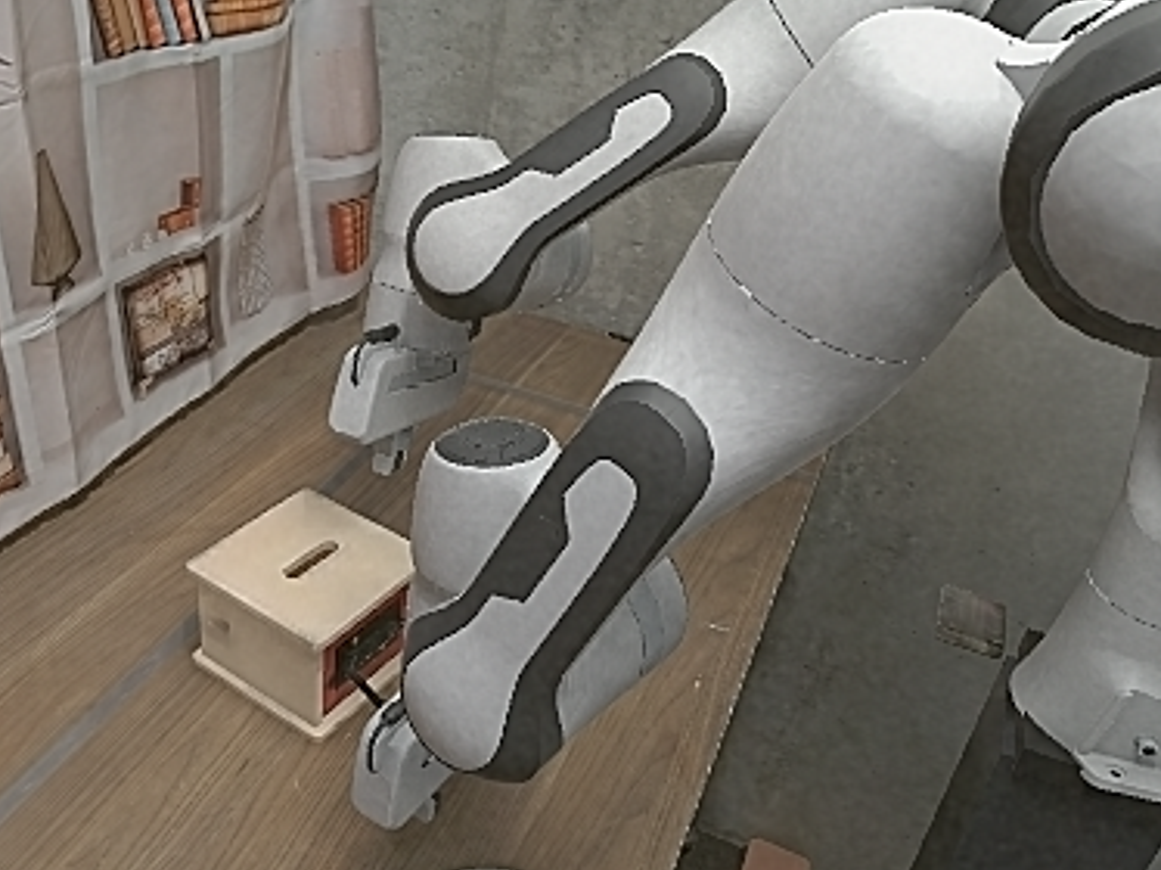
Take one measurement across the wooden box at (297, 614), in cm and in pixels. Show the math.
Real span: about 18.2 cm
Edge pixels: (245, 695), (362, 516)
Span in the image = sqrt((362 - 245)^2 + (695 - 516)^2) = 214 px
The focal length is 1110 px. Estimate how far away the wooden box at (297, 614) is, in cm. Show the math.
Distance from the camera = focal length * real span / span in the image = 1110 * 18.2 / 214 = 94.4 cm
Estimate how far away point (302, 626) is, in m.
0.87
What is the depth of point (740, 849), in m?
1.90
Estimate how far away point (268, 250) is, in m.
1.41
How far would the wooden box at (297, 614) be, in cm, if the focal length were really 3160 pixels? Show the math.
Distance from the camera = focal length * real span / span in the image = 3160 * 18.2 / 214 = 268.7 cm
